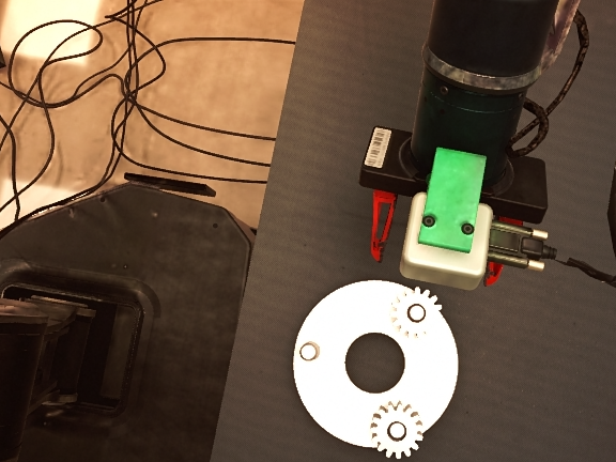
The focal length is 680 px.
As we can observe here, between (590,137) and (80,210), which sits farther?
(80,210)

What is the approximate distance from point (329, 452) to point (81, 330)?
71.7cm

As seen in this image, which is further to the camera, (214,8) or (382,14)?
(214,8)

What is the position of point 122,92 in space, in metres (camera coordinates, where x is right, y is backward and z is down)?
(-0.426, -1.584, -0.319)

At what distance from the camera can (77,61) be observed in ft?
5.297

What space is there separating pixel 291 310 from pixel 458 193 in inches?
10.76

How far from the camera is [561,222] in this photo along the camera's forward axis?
1.860 feet

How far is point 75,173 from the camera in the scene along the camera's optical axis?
158.1 centimetres

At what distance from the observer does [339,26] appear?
612mm

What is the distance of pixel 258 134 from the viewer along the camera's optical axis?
154.2 centimetres

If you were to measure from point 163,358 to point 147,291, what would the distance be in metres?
0.121

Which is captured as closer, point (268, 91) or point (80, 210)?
point (80, 210)

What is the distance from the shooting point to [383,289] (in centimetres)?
57.0

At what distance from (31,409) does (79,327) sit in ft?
0.764

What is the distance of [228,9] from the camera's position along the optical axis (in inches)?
62.51

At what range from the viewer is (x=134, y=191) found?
1224mm

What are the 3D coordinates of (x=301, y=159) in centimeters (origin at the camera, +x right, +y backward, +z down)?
(-0.6, -60.0, -6.3)
